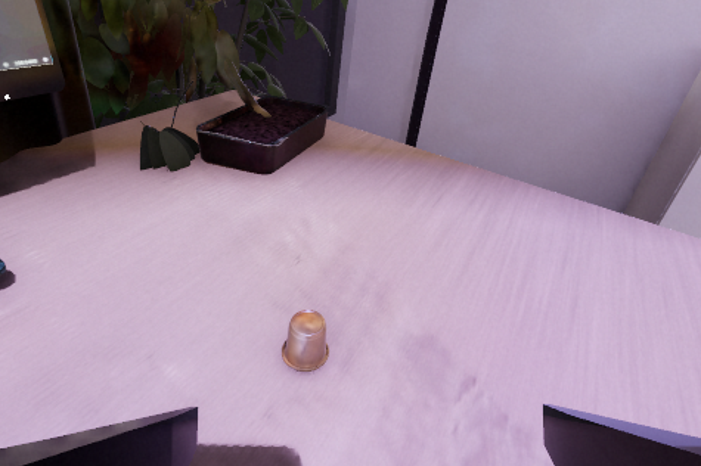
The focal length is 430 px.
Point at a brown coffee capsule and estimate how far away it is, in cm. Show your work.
Position in the image: (307, 342)
Opposite edges: (305, 309), (305, 371)
Size in the image = 371 − 309 = 62 px
Actual size ≈ 3.8 cm
Depth = focal length × actual size ÷ size in the image = 430 × 3.8 ÷ 62 = 26.4 cm
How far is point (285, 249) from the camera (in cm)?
36.7
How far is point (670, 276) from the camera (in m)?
0.41
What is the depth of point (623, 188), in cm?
164.0
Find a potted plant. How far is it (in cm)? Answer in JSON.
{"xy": [226, 137], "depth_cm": 45.2}
